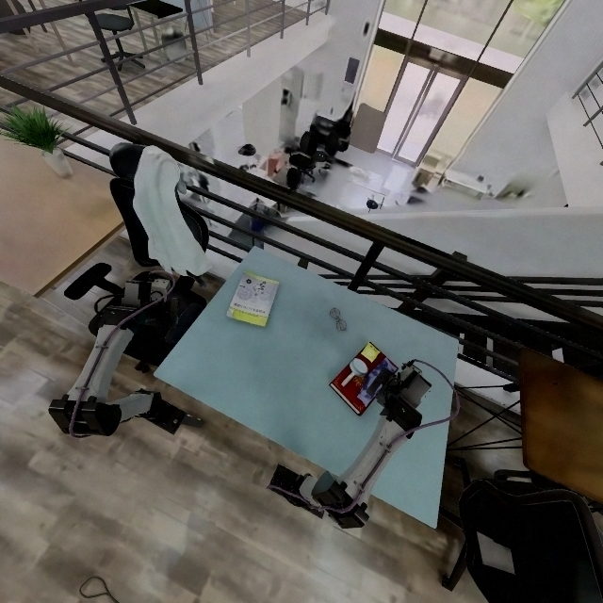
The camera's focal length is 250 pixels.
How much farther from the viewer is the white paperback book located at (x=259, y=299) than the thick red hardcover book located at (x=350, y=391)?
0.6 feet

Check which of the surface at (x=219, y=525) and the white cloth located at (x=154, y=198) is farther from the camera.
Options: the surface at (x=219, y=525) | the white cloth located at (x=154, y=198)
the surface at (x=219, y=525)

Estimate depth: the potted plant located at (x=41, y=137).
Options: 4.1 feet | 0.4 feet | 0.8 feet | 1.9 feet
4.1 feet

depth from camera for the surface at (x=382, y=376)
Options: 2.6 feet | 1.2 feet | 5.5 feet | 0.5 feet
2.6 feet

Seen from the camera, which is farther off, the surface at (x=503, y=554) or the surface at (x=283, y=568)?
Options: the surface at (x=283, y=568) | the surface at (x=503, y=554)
the surface at (x=283, y=568)

